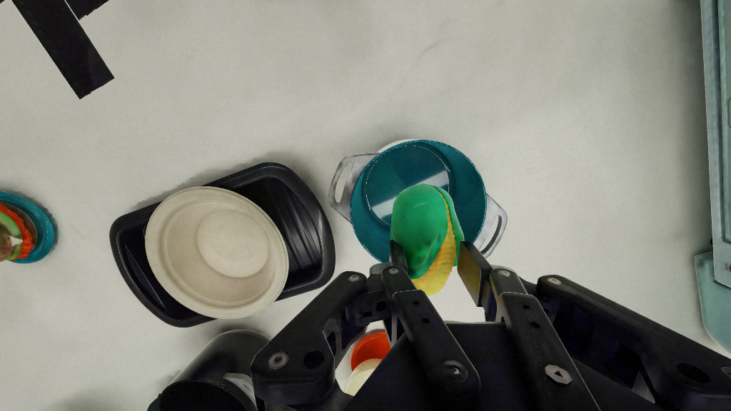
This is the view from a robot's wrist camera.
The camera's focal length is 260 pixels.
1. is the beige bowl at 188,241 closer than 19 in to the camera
yes
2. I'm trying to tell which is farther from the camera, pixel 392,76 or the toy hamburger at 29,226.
Looks like the toy hamburger at 29,226.
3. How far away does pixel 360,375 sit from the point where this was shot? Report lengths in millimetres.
351 mm or so.
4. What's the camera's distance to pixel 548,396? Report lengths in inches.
The depth is 2.4 in.
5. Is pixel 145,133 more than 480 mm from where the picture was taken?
no
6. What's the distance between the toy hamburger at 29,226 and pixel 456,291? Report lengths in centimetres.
roughly 52.0 cm
